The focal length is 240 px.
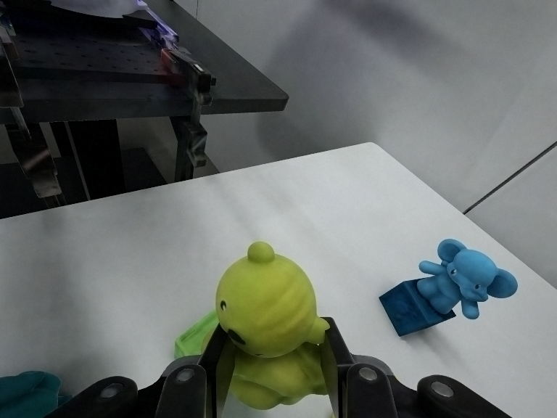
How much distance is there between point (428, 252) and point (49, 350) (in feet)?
1.788

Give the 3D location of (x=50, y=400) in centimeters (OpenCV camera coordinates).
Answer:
(-15.1, 12.6, 16.0)

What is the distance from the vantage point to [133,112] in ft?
1.006

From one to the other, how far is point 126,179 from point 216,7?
2.923 ft

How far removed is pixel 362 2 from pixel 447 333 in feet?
2.662

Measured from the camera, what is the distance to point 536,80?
474 mm

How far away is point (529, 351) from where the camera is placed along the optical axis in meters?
0.381

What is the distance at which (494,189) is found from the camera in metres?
0.565

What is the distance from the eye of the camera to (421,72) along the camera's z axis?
60.8 cm

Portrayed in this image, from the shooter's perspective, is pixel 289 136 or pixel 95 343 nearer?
pixel 95 343

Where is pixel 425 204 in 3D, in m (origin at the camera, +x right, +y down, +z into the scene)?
(0.357, -0.011, 0.588)

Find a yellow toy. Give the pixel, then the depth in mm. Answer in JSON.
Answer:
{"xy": [262, 376], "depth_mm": 113}

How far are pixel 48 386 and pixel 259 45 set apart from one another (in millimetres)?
1146

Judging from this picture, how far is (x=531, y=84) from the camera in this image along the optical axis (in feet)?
1.576

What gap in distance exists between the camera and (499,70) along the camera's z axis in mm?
508

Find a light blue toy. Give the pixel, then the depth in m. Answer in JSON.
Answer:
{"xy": [471, 278], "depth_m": 0.254}

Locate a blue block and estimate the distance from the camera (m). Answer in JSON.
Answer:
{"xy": [411, 316], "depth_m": 0.306}

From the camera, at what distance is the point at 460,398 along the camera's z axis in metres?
0.063

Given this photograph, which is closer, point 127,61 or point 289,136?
point 127,61

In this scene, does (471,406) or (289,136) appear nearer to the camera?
(471,406)
